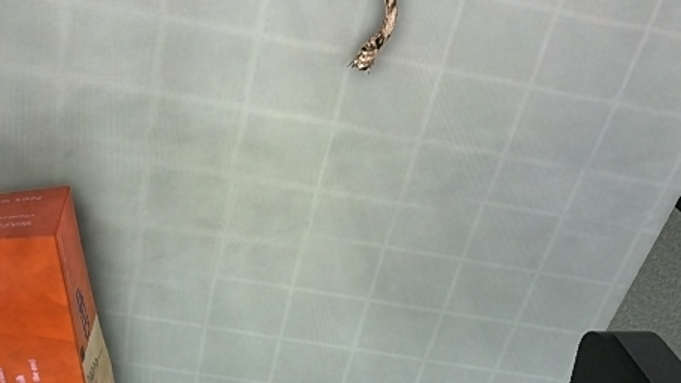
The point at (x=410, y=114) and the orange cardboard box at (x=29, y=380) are 0.253 metres apart.
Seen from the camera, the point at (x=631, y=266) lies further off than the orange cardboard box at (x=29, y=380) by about 0.059 metres.
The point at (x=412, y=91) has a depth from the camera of 0.350 metres.
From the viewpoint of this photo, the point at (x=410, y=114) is 0.356 metres away.
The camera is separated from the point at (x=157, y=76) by 0.333 metres.
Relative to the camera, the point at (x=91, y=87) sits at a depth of 0.332 metres.
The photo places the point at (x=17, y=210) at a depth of 0.335 metres.
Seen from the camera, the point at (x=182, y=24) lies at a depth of 0.323 metres.
